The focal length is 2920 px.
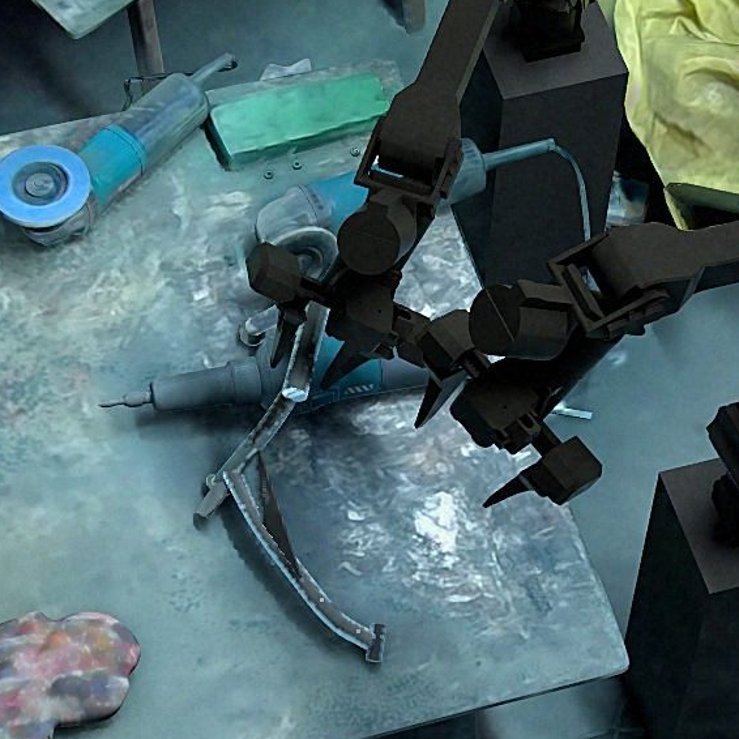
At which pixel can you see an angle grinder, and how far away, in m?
(170, 110), 2.964 m

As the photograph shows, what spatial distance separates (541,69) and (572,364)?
0.79 m

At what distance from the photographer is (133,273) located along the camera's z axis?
2927 millimetres

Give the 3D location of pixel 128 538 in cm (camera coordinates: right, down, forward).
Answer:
(-22.8, 16.0, 275.4)

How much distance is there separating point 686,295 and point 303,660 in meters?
0.56

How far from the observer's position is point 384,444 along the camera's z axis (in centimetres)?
282.3

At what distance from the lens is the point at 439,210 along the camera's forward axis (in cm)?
298.1

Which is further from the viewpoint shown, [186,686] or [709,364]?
[709,364]

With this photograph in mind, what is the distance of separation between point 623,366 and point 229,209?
582mm

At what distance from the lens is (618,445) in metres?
3.27

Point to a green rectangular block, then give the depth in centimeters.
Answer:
[297, 123], 300.0 centimeters

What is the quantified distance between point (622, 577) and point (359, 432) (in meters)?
0.48

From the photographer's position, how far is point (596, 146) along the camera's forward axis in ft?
10.45

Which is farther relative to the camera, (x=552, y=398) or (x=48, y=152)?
(x=48, y=152)

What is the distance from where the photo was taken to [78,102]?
3500 mm

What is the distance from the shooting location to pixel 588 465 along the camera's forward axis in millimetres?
2419

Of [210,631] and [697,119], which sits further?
[697,119]

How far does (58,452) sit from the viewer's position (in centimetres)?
280.6

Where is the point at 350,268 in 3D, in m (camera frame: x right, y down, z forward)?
(-0.017, -0.091, 2.613)
